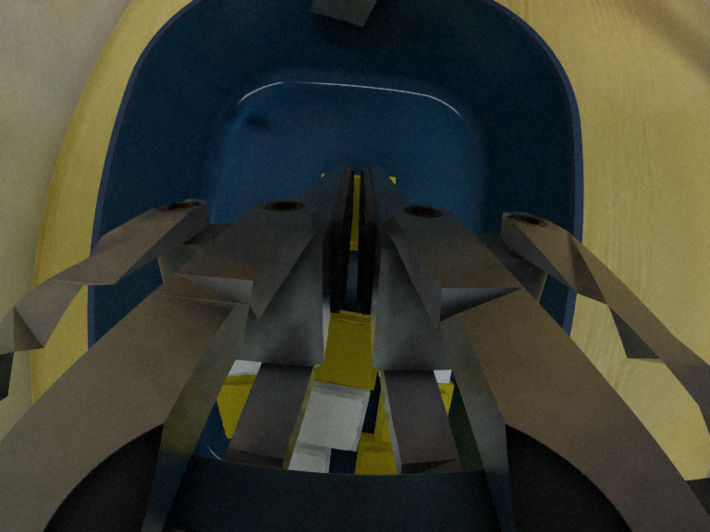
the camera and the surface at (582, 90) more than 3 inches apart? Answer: yes
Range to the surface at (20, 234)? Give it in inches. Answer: Maybe 5.2 inches.
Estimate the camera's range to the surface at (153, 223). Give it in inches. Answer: 1.6 inches.
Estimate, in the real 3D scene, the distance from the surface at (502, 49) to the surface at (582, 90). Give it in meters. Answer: About 0.092 meters, straight-line.
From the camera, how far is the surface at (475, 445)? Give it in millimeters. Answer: Depth: 119 millimeters.
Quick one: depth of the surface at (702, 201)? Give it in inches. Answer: Around 5.8 inches.
